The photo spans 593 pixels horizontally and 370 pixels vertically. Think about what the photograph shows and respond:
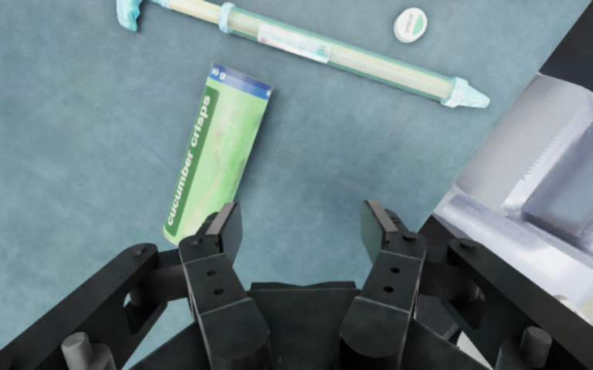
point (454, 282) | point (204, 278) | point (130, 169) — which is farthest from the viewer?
point (130, 169)

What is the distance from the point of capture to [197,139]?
311 mm

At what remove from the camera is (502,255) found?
0.73m

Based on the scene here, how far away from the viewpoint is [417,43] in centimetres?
33.3

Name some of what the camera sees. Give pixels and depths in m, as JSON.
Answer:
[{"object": "small white cylinder", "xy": [409, 28], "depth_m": 0.317}, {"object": "green chips can", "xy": [206, 181], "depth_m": 0.317}]

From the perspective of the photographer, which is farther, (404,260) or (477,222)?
(477,222)

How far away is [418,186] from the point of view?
37.1 centimetres

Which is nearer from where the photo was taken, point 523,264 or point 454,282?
point 454,282

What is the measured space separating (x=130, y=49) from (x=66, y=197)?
0.706 ft

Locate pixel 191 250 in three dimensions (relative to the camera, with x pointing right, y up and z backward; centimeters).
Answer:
(-3.7, -2.3, -10.6)

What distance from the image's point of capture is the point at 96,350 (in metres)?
0.08

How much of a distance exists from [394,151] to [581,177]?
0.30 metres

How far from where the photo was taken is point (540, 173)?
488mm

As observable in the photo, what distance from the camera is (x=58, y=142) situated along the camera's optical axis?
0.39m

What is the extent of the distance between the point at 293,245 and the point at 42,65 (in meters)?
0.38

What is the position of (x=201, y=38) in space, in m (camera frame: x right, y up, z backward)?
(-0.108, 0.167, -0.345)

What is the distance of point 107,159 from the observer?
388 mm

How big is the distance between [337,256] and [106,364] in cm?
34.7
